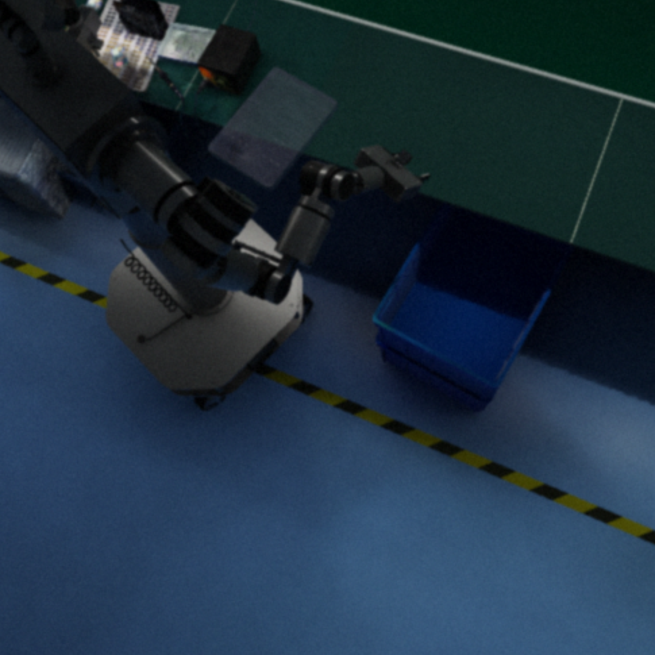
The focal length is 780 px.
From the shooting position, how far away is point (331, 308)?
2.901 m

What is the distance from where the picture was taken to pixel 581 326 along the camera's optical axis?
2799 millimetres

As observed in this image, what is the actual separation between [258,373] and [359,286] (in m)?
0.493

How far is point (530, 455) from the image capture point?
269.5 cm

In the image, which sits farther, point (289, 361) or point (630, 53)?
point (289, 361)

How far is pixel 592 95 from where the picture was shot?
2.179 meters

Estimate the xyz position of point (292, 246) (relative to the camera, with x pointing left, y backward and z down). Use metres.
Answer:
(0.073, -1.604, -0.168)

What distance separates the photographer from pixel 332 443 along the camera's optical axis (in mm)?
2765

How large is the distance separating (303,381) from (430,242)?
27.64 inches

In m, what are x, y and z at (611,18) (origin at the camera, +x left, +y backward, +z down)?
(-0.833, -2.248, -0.908)

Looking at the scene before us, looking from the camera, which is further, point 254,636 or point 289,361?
point 289,361

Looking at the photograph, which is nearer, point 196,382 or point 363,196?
point 196,382

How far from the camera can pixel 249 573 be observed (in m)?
2.673

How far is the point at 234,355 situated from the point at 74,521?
2.883 ft

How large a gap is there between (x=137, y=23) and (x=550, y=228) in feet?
4.476

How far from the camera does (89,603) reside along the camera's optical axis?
8.836 feet

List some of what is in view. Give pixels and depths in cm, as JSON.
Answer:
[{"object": "black soldering station", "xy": [228, 58], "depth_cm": 220.7}, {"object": "black fume fan", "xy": [145, 19], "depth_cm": 226.2}]

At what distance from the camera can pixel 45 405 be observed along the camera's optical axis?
2898mm
